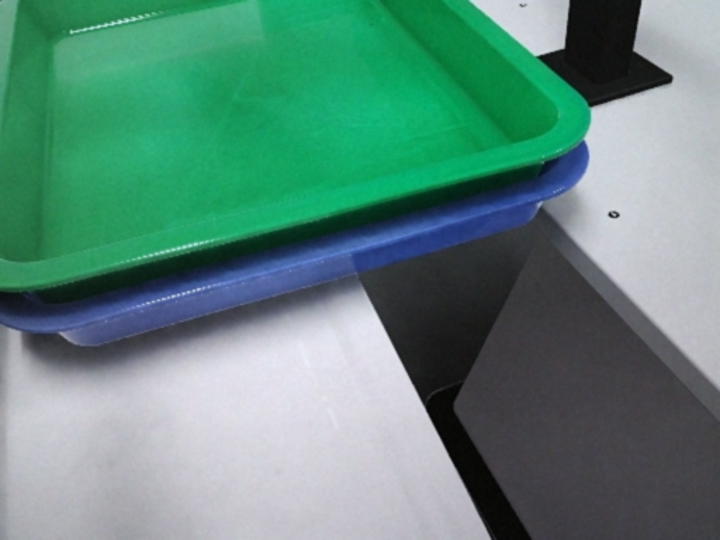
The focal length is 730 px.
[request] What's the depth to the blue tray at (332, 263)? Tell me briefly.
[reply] 11.7 inches from the camera.
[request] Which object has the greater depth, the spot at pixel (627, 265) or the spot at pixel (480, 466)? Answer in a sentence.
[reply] It would be the spot at pixel (480, 466).
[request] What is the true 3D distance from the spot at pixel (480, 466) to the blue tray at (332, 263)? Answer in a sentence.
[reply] I get 28.0 inches.
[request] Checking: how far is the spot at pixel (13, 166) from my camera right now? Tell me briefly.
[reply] Depth: 12.4 inches.
